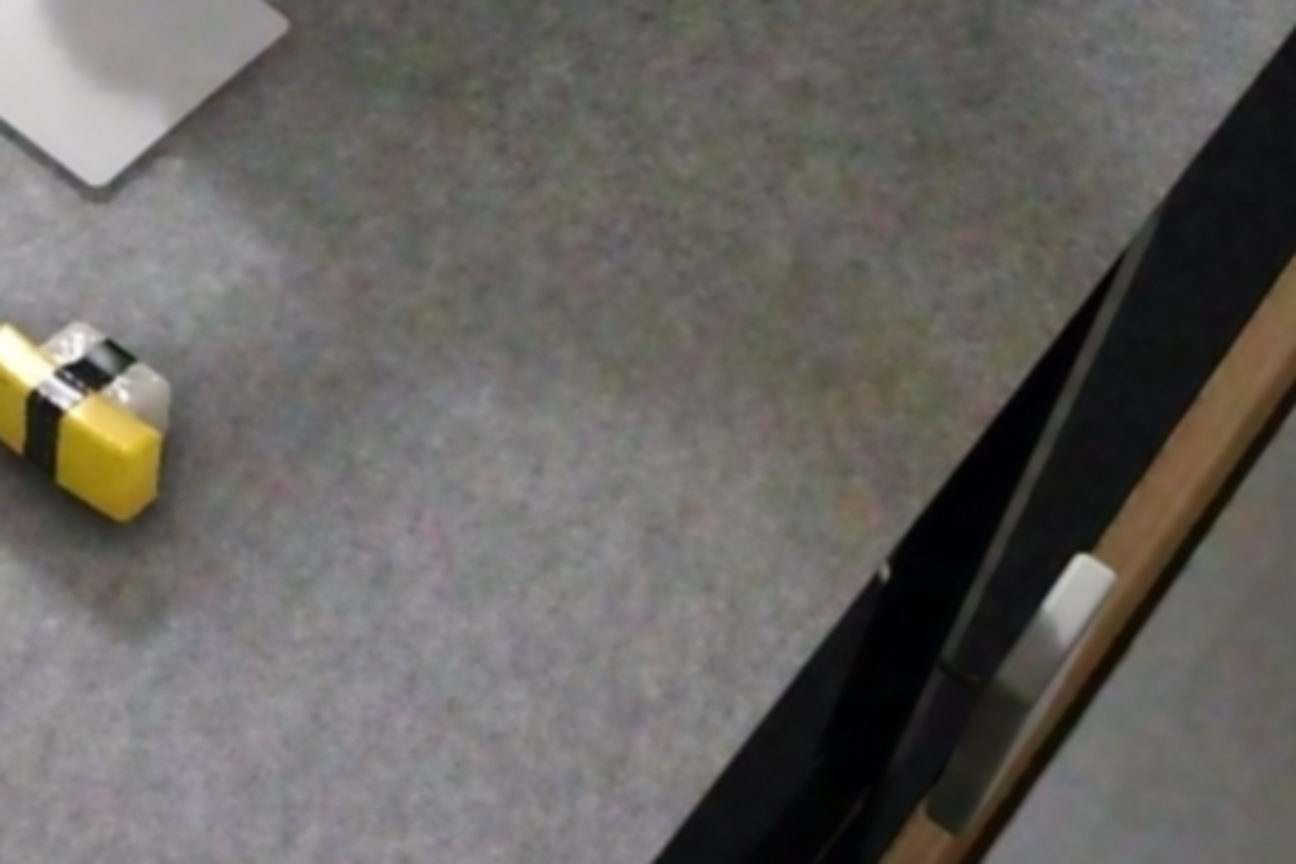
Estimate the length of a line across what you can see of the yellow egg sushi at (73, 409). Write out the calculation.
Real span: about 2.8 cm
Edge pixels: (34, 465), (119, 346)
Span in the image = sqrt((119 - 34)^2 + (465 - 346)^2) = 146 px
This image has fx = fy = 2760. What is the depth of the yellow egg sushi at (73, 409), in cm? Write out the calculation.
Distance = focal length * real span / span in the image = 2760 * 2.8 / 146 = 52.9 cm
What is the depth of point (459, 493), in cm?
54.8
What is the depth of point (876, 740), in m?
1.127
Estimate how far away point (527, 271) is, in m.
0.581
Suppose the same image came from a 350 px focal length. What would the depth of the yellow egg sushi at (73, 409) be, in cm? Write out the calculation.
Distance = focal length * real span / span in the image = 350 * 2.8 / 146 = 6.7 cm
